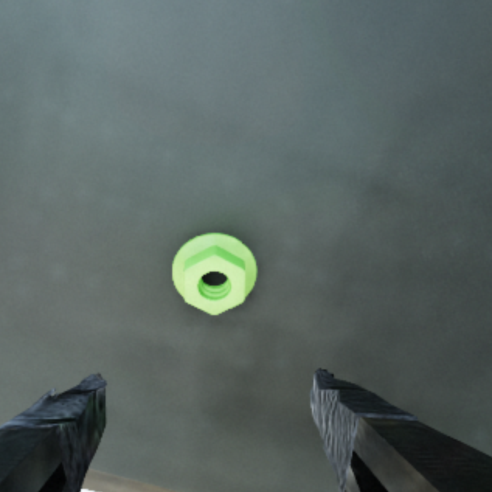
Verify: width of the green hexagonal ring > 6 centimetres? Write 1 for yes and 0 for no.
0
